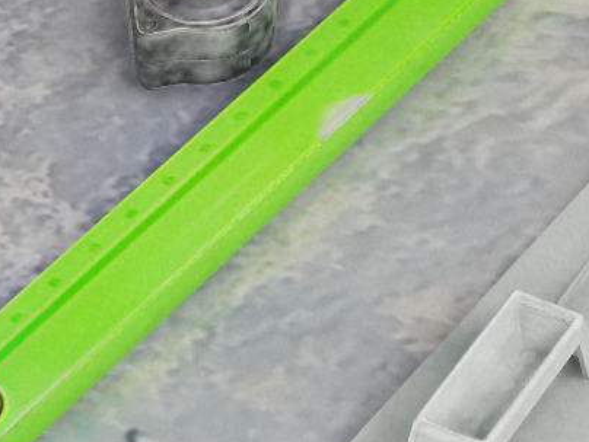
Question: How far away does the tape measure @ 174,8 sit from the point where this was shot?
Options: 0.75 meters | 1.56 meters
Answer: 1.56 meters

Question: Where along the depth axis is the surface at 188,431, counting from the camera?
Options: 1.43 meters | 0.43 meters | 0.79 meters
Answer: 1.43 meters

Question: Estimate the camera's range to the surface at 494,422.
Options: 0.86 meters | 1.39 meters
Answer: 1.39 meters

Question: Calculate the distance from the tape measure @ 174,8 to the surface at 562,428.
Options: 0.46 meters | 0.78 meters | 0.28 meters | 0.16 meters
Answer: 0.28 meters

Question: From where this photo was taken, how far away is the surface at 562,428?
Options: 1.43 meters | 2.45 meters
Answer: 1.43 meters

Question: Quick one: depth of the surface at 47,89?
Options: 2.81 meters | 4.98 meters | 1.58 meters | 8.85 meters
Answer: 1.58 meters

Question: distance camera the surface at 233,241
Options: 0.83 meters | 1.50 meters | 2.72 meters | 0.46 meters
Answer: 1.50 meters

